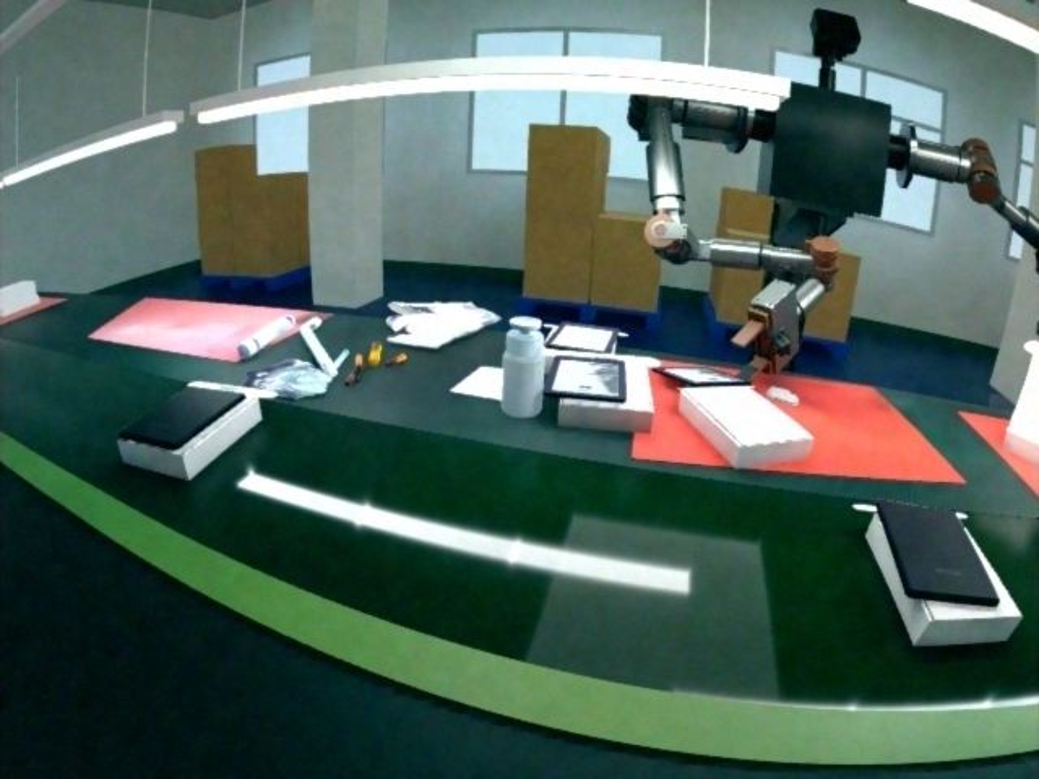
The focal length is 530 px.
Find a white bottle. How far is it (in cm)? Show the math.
Location: (520, 352)
Edge pixels: (520, 416), (526, 316)
Span in the image = √((526 − 520)² + (416 − 316)²) = 100 px
Physical span ≈ 13.8 cm
Depth = focal length × physical span ÷ span in the image = 530 × 13.8 ÷ 100 = 73.1 cm
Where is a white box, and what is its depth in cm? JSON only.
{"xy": [734, 429], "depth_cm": 64.2}
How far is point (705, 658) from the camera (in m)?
0.360
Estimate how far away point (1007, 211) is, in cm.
83.8
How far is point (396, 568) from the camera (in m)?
0.446
